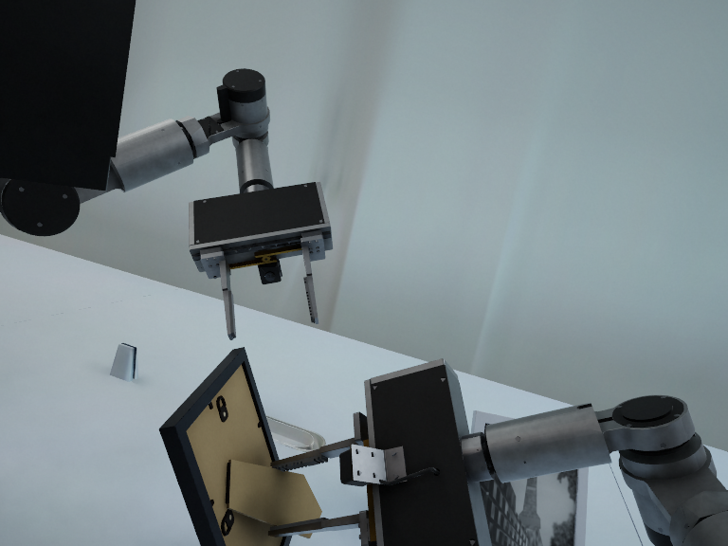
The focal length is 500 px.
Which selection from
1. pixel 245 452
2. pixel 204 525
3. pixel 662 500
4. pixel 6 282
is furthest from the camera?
pixel 6 282

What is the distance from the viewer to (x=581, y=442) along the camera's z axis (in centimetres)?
35.3

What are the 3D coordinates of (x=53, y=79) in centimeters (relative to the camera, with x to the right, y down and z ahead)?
(-8.0, -5.0, 12.8)

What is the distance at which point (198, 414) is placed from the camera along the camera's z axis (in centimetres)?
38.1

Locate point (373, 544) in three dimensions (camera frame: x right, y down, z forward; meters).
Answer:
(0.007, 0.211, 0.388)

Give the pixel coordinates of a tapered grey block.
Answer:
(126,372)

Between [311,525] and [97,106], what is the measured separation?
0.385 m

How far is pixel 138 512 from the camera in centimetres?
58.7

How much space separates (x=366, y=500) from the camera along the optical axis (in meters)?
0.702

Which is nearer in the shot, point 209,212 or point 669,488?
point 669,488

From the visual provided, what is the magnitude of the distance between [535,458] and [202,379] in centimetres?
75.0

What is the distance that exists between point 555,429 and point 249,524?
26.7cm

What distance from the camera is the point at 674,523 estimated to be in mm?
286

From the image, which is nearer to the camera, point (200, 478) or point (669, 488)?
point (669, 488)

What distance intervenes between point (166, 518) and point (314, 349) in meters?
0.708

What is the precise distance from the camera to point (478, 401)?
3.832 feet

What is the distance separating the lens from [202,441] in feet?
1.260

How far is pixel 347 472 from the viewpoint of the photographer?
0.385 metres
